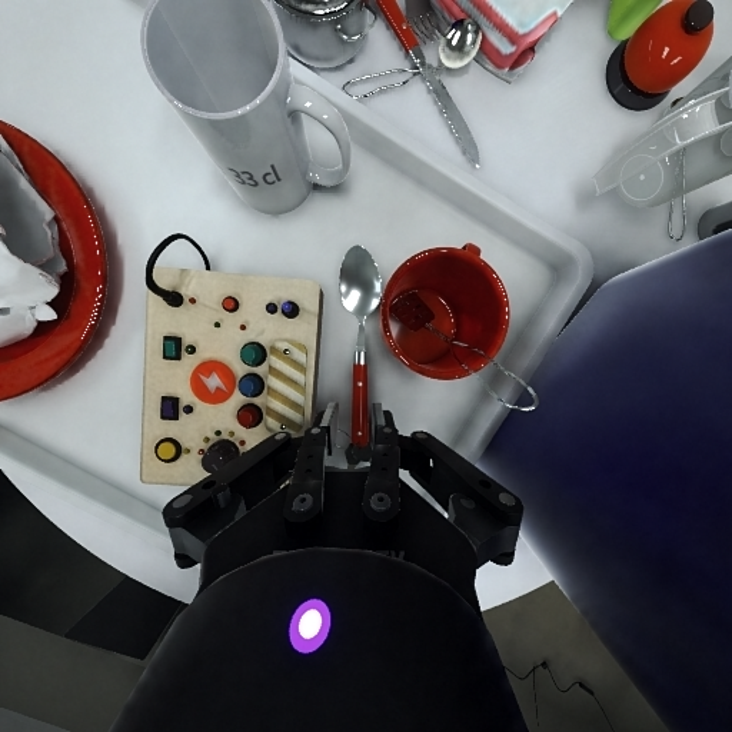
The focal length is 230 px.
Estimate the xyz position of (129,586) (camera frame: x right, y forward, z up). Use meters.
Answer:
(-0.926, 0.902, -0.864)

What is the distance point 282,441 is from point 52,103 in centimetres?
39.5

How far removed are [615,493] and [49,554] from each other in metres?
1.851

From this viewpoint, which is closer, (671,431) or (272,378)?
(671,431)

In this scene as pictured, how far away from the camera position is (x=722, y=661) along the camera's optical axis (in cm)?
7.0

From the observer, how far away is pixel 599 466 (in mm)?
126

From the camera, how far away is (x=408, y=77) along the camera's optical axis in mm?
232

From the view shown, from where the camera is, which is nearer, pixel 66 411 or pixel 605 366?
pixel 605 366

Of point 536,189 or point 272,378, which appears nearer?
point 272,378

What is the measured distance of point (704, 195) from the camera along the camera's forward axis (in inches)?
9.69

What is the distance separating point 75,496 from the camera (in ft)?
0.691

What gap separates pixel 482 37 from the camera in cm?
21.8

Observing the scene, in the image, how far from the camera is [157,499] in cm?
23.8

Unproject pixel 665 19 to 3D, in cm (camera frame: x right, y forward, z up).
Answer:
(26.1, 20.1, 30.2)

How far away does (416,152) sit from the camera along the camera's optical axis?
209mm

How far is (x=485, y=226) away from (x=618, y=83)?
0.194 metres

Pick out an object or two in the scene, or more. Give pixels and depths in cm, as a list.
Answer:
- spoon [358, 280]: 22.5 cm
- red bell [655, 67]: 21.1 cm
- clear measuring jug [668, 149]: 17.6 cm
- wooden control box [223, 375]: 20.6 cm
- white mug [209, 83]: 17.3 cm
- red plate [86, 292]: 21.0 cm

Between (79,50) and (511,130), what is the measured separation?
423 millimetres
